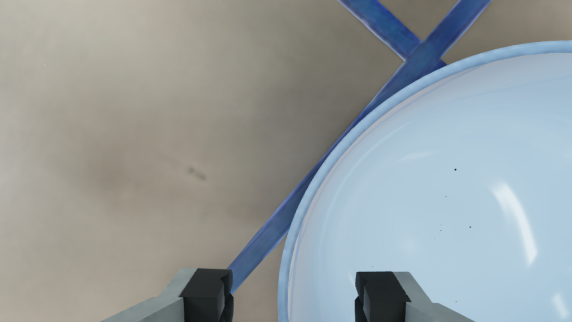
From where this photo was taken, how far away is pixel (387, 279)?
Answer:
approximately 0.080 m
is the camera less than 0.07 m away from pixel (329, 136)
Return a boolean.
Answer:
false
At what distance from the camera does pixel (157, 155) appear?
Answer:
approximately 0.136 m
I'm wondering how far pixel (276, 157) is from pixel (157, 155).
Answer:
approximately 0.055 m
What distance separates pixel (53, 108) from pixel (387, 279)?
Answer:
approximately 0.154 m
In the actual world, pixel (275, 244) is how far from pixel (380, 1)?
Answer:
approximately 0.115 m
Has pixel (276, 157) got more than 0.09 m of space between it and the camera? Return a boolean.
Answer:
true
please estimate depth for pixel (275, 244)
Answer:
approximately 0.140 m
